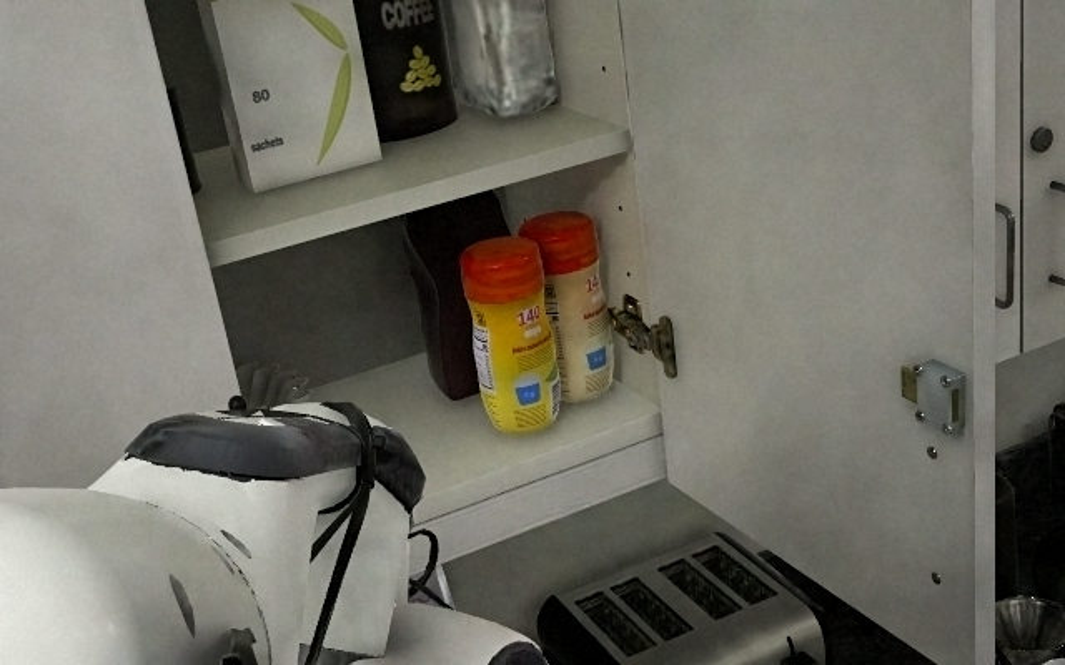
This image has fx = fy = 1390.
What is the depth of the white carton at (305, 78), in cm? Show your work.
Physical size ≈ 12.4 cm
Opposite edges: (219, 98), (364, 65)
Apparent size = sqrt((364 - 219)^2 + (98 - 65)^2) = 149 px
Depth = focal length * physical size / apparent size = 1390 * 12.4 / 149 = 115.7 cm
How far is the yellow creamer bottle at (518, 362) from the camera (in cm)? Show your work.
Physical size ≈ 7.2 cm
Opposite edges: (477, 368), (555, 357)
Apparent size = sqrt((555 - 477)^2 + (368 - 357)^2) = 79 px
Depth = focal length * physical size / apparent size = 1390 * 7.2 / 79 = 126.7 cm
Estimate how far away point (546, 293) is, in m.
1.287
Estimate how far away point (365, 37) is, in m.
1.223
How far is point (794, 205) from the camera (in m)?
1.005
